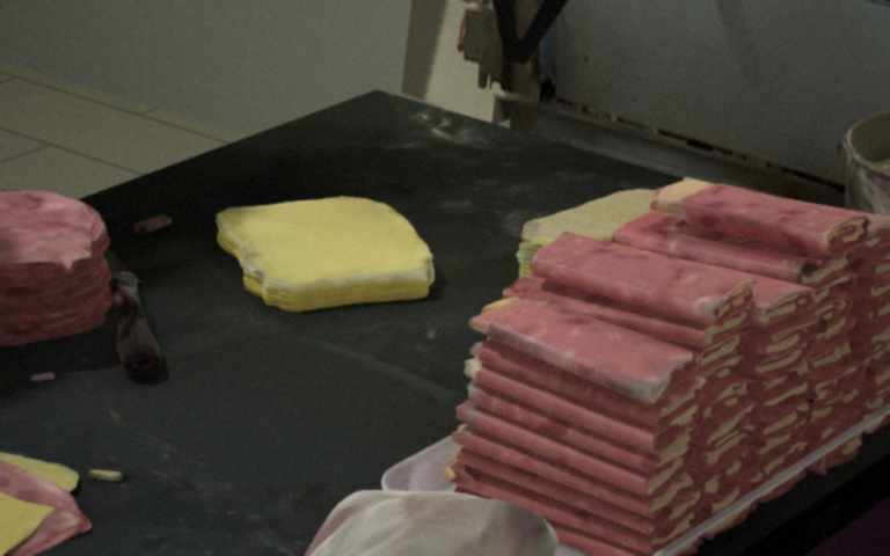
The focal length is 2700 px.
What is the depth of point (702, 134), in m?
2.231
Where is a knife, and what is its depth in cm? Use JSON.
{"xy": [146, 363], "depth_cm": 172.9}
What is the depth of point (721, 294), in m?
1.514
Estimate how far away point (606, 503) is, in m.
1.511
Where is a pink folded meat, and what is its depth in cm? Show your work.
Pixel: (801, 226)
Edge pixels: (653, 191), (865, 241)
Span in pixels = sqrt((865 - 653)^2 + (241 - 191)^2) = 218 px
Actual span ≈ 13.3 cm
Depth = focal length * actual span / span in pixels = 2700 * 13.3 / 218 = 164.7 cm
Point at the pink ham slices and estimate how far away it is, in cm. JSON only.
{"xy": [48, 222], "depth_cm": 178.5}
